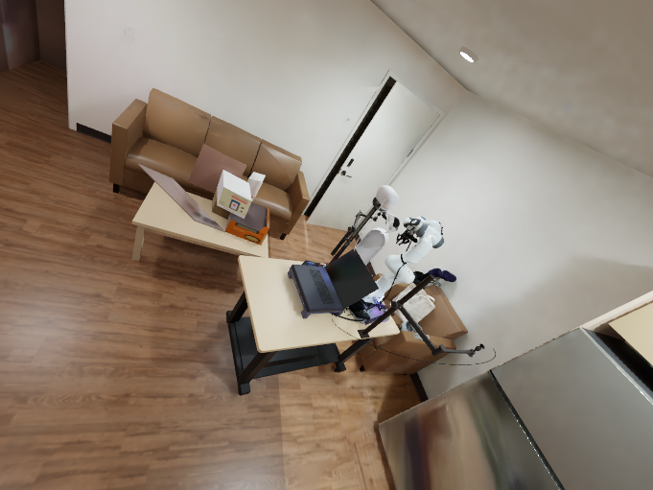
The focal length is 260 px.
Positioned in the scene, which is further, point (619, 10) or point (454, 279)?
point (454, 279)

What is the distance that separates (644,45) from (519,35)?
60.0 centimetres

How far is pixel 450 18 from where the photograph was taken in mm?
1719

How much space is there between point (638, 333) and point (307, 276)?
1671 millimetres

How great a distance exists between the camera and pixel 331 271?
1.893m

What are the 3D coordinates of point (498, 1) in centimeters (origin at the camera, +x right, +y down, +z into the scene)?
(73.2, -103.5, 119.5)

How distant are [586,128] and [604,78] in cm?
88.2

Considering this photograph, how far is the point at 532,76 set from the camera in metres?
1.662

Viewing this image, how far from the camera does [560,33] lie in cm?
110.2

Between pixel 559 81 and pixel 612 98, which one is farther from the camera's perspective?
pixel 559 81

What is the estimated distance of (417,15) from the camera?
2.095 meters

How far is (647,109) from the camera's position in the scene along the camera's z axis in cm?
117.2

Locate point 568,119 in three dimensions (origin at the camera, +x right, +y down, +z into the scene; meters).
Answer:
(1.675, -0.856, 1.918)

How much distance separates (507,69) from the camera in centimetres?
183.8

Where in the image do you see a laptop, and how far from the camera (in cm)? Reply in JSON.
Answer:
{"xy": [316, 286], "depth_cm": 173.3}

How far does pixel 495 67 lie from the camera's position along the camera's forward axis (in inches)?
77.50

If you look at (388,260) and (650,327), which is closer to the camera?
(650,327)

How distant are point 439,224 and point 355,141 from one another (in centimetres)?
205.0
